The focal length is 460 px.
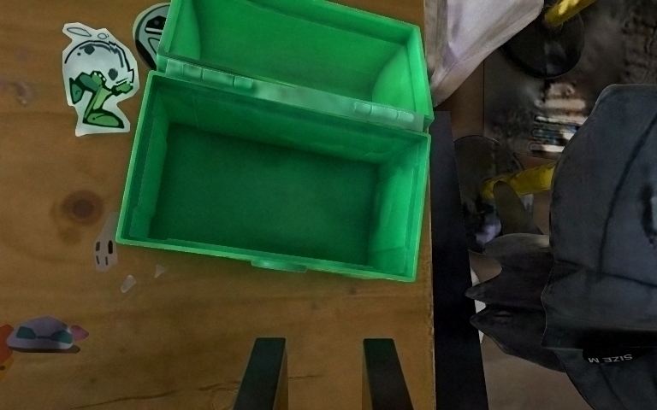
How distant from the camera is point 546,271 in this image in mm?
694

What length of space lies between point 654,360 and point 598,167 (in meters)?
0.22

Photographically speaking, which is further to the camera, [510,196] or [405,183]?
[510,196]

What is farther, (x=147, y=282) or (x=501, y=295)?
(x=501, y=295)

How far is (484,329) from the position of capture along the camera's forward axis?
778 millimetres

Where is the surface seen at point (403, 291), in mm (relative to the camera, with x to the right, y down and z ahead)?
(47, 54, 285)

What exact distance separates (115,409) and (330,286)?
0.425 feet

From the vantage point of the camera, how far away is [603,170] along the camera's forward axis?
1.413 ft

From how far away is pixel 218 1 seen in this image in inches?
10.07

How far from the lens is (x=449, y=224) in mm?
906

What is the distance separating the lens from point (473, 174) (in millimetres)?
1340

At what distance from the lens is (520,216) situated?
3.457 ft

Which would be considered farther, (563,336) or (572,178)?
(563,336)

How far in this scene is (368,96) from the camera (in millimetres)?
291

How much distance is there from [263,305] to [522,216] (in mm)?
923

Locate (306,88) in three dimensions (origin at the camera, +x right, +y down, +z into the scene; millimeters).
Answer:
(-10, -56, 219)

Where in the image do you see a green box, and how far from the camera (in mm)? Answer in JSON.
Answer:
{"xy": [268, 137], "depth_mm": 259}

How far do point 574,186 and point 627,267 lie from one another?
0.306 feet
